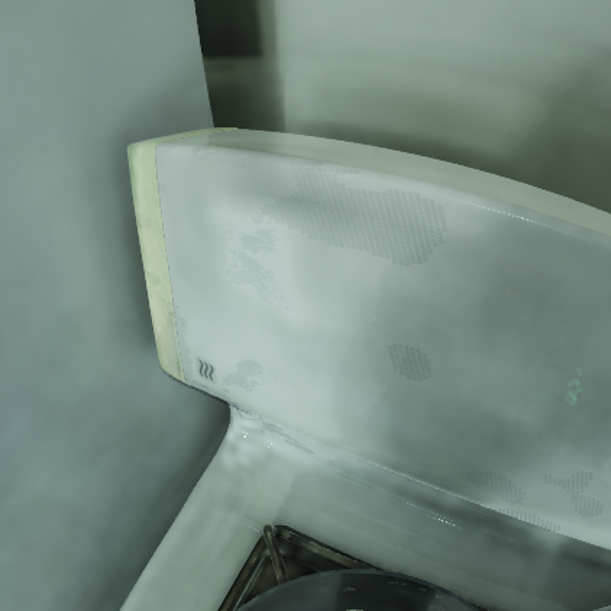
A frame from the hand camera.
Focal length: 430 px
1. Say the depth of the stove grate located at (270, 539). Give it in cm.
27.3
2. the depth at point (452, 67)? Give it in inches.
11.1
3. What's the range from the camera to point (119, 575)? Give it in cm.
30.6
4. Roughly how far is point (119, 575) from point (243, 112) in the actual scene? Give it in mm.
451
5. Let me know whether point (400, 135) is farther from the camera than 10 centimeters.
Yes
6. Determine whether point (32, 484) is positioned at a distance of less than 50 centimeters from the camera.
Yes
